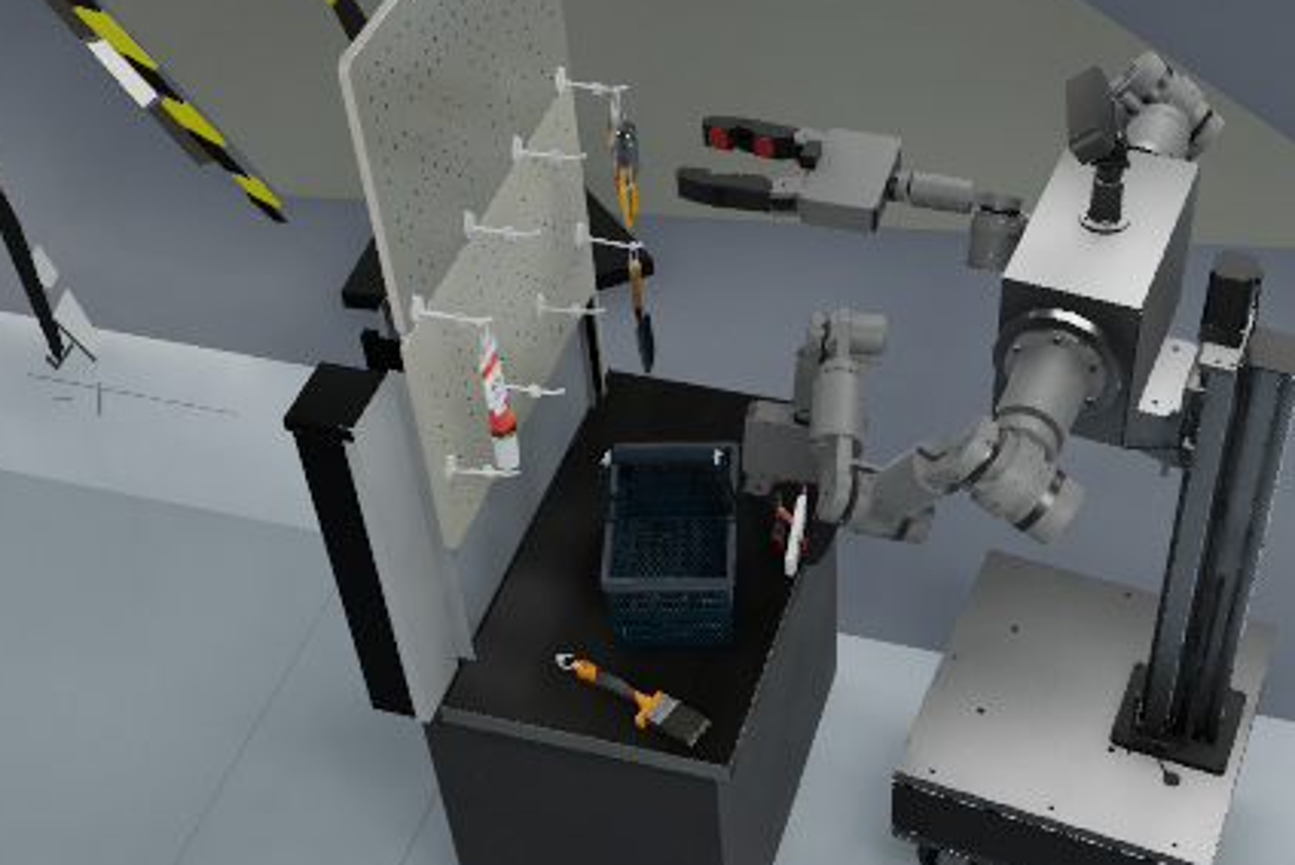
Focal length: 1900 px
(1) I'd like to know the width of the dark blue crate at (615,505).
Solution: 0.6 ft.
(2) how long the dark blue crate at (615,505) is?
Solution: 1.1 ft.
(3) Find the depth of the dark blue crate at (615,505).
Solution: 9.5 ft.
